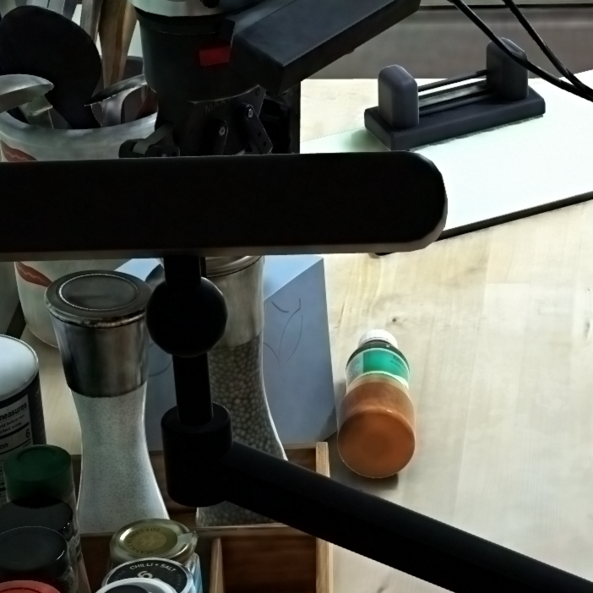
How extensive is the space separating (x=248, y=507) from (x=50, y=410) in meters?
1.075

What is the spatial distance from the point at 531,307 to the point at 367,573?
35.8 centimetres

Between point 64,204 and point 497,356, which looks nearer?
point 64,204

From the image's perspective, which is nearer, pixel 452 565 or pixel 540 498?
pixel 452 565

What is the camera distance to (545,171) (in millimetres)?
2329

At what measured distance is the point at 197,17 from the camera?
167.3cm

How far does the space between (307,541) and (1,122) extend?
16.75 inches

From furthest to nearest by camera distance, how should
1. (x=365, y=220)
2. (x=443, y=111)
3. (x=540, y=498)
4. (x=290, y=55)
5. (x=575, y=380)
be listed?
(x=443, y=111) → (x=575, y=380) → (x=540, y=498) → (x=290, y=55) → (x=365, y=220)

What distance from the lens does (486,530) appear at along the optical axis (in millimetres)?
1896

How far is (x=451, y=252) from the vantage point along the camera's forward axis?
223.3cm

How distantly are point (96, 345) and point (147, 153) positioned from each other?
149mm

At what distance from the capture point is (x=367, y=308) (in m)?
2.164

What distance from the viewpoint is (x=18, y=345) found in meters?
1.835

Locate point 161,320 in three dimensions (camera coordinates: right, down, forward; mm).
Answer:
(-44, 8, 970)

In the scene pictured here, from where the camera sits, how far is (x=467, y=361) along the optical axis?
208.7 centimetres

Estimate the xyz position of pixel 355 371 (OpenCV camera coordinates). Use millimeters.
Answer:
(40, 51, 2006)

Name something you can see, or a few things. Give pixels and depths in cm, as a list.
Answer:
- brown bottle (384,416): 193.2 cm
- black holder (481,100): 240.7 cm

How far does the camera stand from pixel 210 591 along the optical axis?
1.763m
